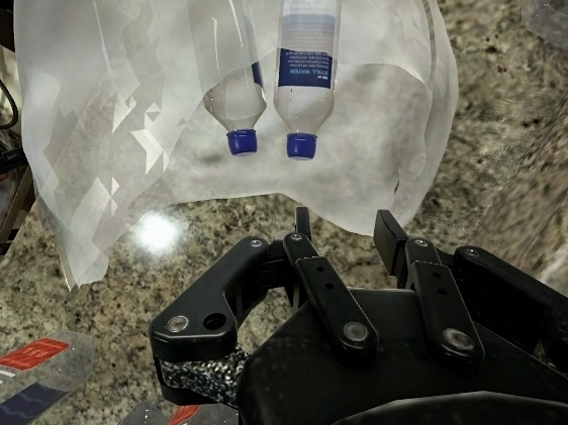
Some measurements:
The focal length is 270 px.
the bottle at 58,362 → pixel 330,254 length: 31.7 centimeters
foreground pick, pixel 330,254 vs pixel 249,382: pixel 249,382
the bottle at 58,362 distance from viewpoint: 29.9 centimeters
pixel 467,322 camera depth: 7.4 centimeters
pixel 509,256 or pixel 458,8 in front: pixel 509,256
